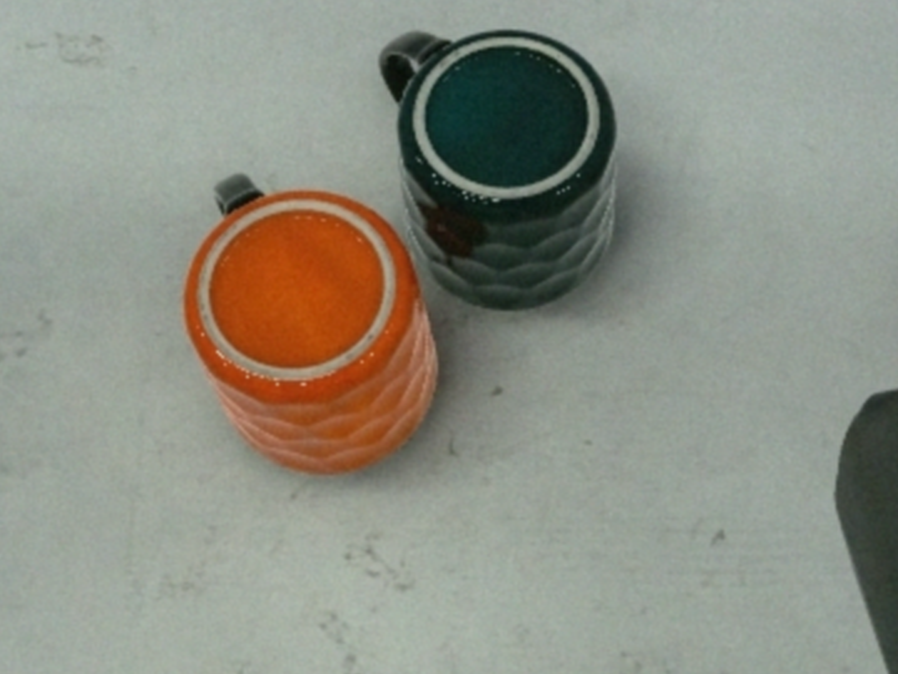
Laterally, the orange mug seen at [307, 279] lies away from the gripper tips by 68 millimetres left.
The off-center distance of the dark green mug seen at [523, 138] from the gripper centerline is 10 millimetres right.
Measured against the claw, the surface at [349, 446] lies left.
Ignoring sideways offset, the surface at [349, 446] is ahead of the fingertips along the gripper's axis by 300 millimetres.
The surface at [451, 68] lies roughly 409 millimetres from the fingertips.
